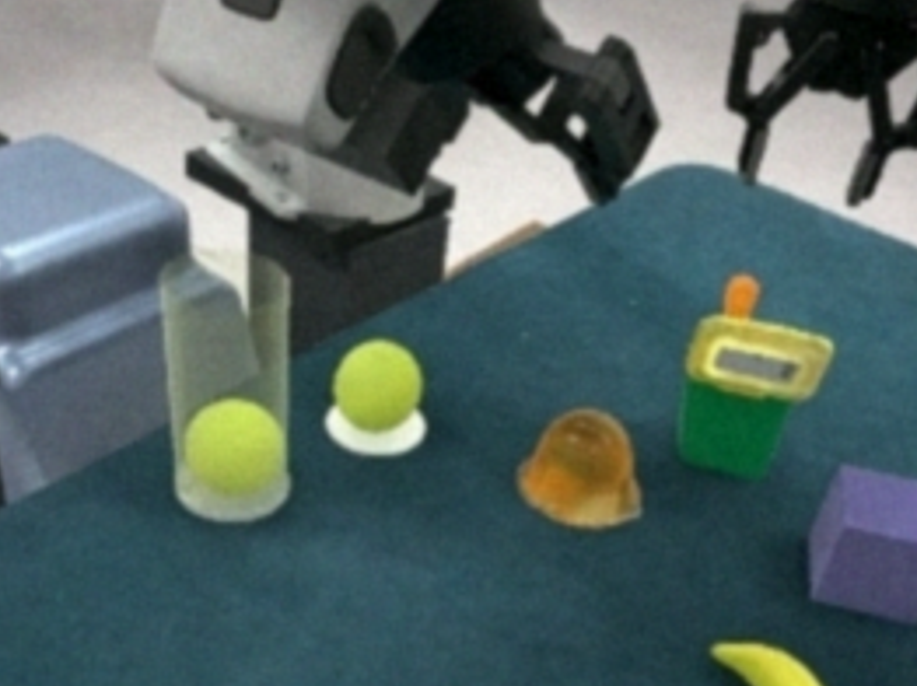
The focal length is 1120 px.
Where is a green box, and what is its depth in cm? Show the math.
Pixel: (733, 428)
Opposite edges: (682, 381), (790, 408)
Size in pixels = √((790 - 682)² + (408 - 381)²) = 111 px
Actual size ≈ 7.9 cm
Distance = focal length × actual size / size in pixels = 1120 × 7.9 / 111 = 79.7 cm
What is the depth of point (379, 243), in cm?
105.8
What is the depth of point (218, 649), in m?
0.646
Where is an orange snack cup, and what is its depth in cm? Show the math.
Pixel: (582, 460)
Opposite edges: (518, 469), (632, 469)
Size in pixels = 632 - 518 = 114 px
Actual size ≈ 8.3 cm
Distance = focal length × actual size / size in pixels = 1120 × 8.3 / 114 = 81.5 cm
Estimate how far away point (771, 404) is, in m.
0.807
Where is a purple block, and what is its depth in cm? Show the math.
Pixel: (887, 572)
Opposite edges: (866, 611), (897, 476)
Size in pixels = √((897 - 866)² + (611 - 476)²) = 139 px
Actual size ≈ 9.4 cm
Distance = focal length × actual size / size in pixels = 1120 × 9.4 / 139 = 75.7 cm
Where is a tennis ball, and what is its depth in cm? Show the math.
Pixel: (393, 379)
Opposite edges: (346, 355), (409, 417)
Size in pixels = √((409 - 346)² + (417 - 355)²) = 88 px
Actual size ≈ 6.2 cm
Distance = focal length × actual size / size in pixels = 1120 × 6.2 / 88 = 78.9 cm
